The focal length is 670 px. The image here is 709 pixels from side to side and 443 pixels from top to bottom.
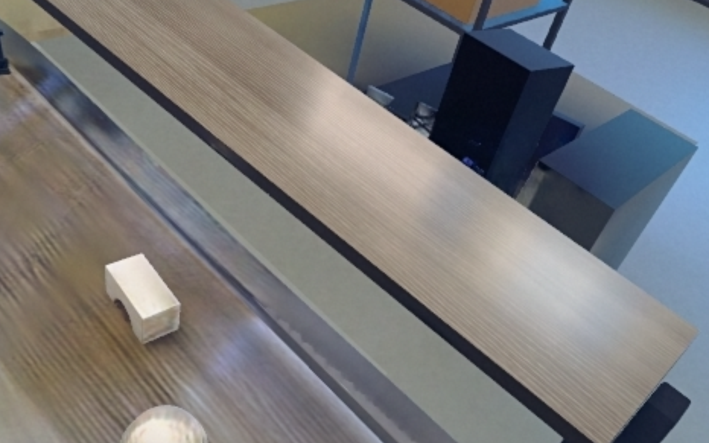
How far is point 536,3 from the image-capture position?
6.624 ft

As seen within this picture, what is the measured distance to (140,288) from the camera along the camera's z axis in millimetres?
493

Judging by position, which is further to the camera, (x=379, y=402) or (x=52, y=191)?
(x=52, y=191)

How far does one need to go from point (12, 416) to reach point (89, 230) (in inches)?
7.07

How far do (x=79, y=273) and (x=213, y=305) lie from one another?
0.108 metres

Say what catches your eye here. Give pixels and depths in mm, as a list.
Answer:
- arch block [146, 296]: 489 mm

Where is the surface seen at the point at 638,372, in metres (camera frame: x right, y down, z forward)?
(0.168, 0.089, 0.399)

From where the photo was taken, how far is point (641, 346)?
0.416 meters

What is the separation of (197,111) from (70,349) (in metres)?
0.193

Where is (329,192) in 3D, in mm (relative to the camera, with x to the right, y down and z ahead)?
(-17, -20, 464)

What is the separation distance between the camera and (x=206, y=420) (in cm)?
45.8

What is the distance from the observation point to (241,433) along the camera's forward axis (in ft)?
1.498

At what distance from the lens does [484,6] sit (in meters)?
1.711

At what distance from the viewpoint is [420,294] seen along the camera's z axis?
1.340ft

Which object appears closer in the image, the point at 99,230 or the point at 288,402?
the point at 288,402

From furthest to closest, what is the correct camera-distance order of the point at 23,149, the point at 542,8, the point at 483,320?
the point at 542,8, the point at 23,149, the point at 483,320

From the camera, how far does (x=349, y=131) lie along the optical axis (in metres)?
0.527

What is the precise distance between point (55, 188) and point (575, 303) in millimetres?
446
